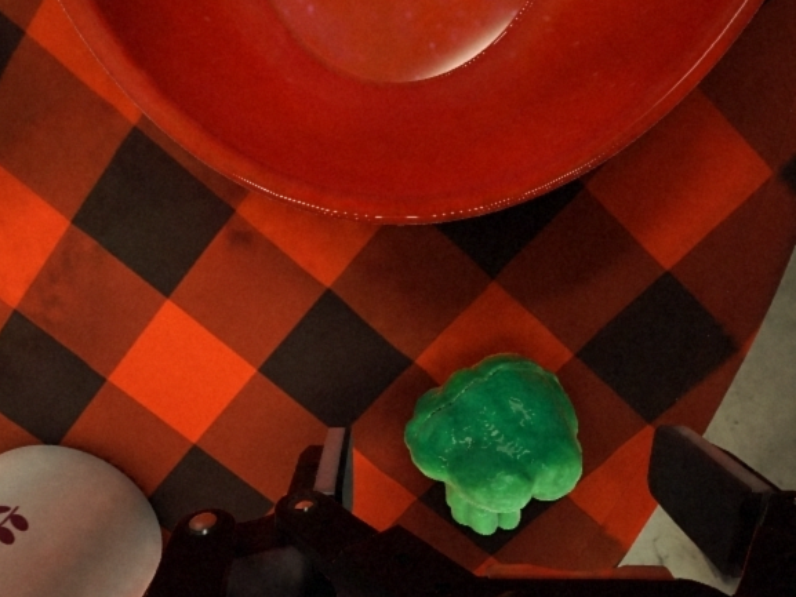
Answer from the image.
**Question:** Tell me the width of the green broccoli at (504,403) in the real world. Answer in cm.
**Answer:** 5.0 centimetres

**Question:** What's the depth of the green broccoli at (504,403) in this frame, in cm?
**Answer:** 15.3 centimetres

